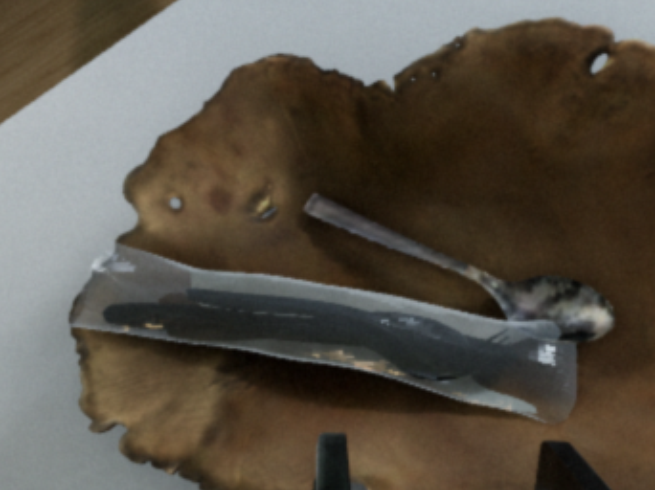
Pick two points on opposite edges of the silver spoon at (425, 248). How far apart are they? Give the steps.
Actual span ~ 16.2 cm
Edge pixels: (310, 198), (610, 330)
Apparent span = sqrt((610 - 310)**2 + (330 - 198)**2) = 328 px
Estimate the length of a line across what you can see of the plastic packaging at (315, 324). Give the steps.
Actual span ~ 22.1 cm
Edge pixels: (86, 278), (576, 378)
Apparent span = sqrt((576 - 86)**2 + (378 - 278)**2) = 500 px
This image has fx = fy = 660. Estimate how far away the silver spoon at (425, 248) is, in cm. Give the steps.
Depth = focal length * actual span / apparent span = 660 * 16.2 / 328 = 32.6 cm
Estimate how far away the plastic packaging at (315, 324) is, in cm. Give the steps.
Depth = focal length * actual span / apparent span = 660 * 22.1 / 500 = 29.2 cm
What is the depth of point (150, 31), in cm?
47.0
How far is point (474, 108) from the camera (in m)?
0.330
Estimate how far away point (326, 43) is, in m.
0.423
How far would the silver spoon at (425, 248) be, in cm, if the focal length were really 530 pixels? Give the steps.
Depth = focal length * actual span / apparent span = 530 * 16.2 / 328 = 26.2 cm
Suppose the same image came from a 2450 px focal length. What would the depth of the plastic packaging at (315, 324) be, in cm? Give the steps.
Depth = focal length * actual span / apparent span = 2450 * 22.1 / 500 = 108.3 cm
